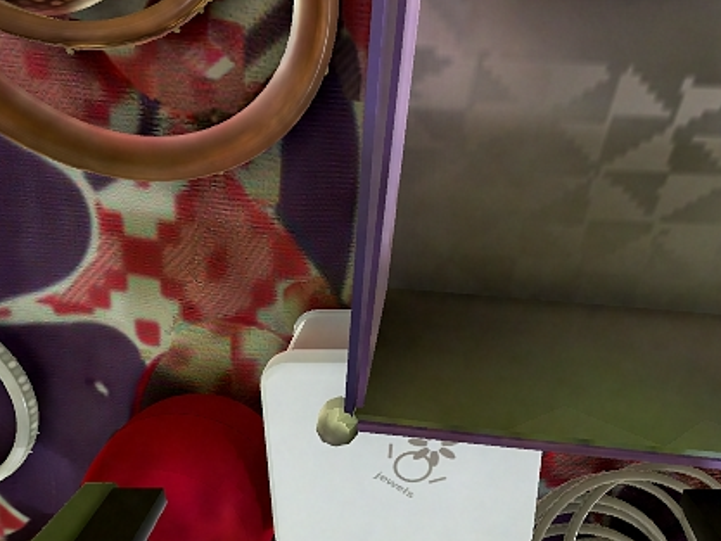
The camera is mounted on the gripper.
1. I'd like the distance from the camera to the single thin white bangle @ [26, 400]. Report lengths in inches. No need to be exact.
around 5 inches
2. Which is at less depth: the point at [542, 189] or the point at [699, 422]?
the point at [699, 422]
3. the camera and the point at [391, 303] less than 8 inches apart? Write 1 for yes and 0 for no.
1
4. distance from camera to the point at [479, 234]? Report lengths in inches. No need to be exact.
around 4 inches
5. Check whether the distance from the camera to the point at [452, 109] exceeds 2 inches. Write 1 for yes and 0 for no.
1
